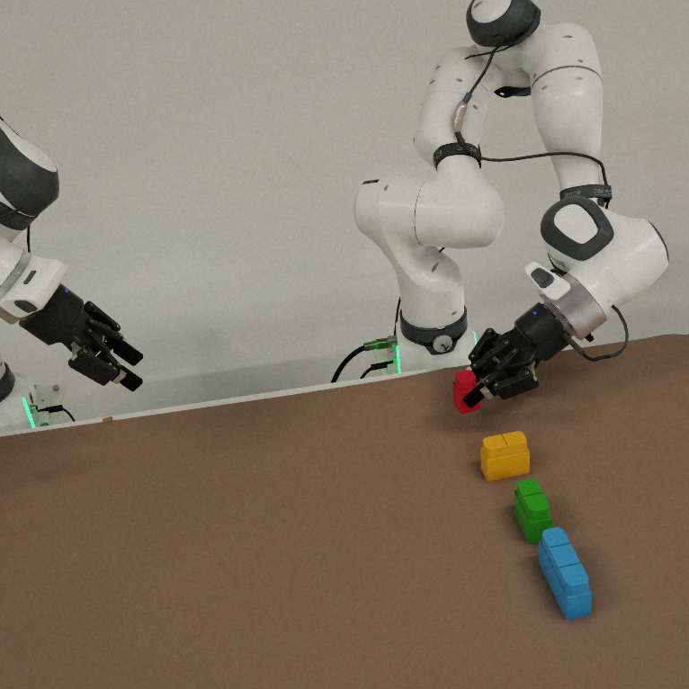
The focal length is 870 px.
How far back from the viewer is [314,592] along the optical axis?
108.0cm

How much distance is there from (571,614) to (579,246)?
50.4 centimetres

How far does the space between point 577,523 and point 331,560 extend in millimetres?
321

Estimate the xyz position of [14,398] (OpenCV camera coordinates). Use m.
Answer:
(-0.586, 0.095, 1.550)

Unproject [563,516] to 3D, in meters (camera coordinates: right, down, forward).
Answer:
(0.286, 0.225, 1.137)

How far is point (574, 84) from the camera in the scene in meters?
1.320

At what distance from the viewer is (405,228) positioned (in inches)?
55.63

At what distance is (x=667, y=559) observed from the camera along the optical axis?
1.060m

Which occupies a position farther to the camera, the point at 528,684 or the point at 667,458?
the point at 667,458

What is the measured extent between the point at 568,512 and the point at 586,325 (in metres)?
0.261

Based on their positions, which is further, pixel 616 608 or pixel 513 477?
pixel 513 477

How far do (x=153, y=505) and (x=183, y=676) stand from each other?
0.999 ft

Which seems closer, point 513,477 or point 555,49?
point 513,477

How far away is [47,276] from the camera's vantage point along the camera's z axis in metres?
1.051

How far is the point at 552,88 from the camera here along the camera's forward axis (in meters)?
1.331

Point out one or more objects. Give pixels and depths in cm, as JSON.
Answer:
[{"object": "green block", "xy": [529, 514], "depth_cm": 108.5}, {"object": "blue block", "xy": [559, 578], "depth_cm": 100.5}]

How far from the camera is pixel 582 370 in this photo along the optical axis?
139.8 cm

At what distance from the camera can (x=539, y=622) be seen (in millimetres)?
1004
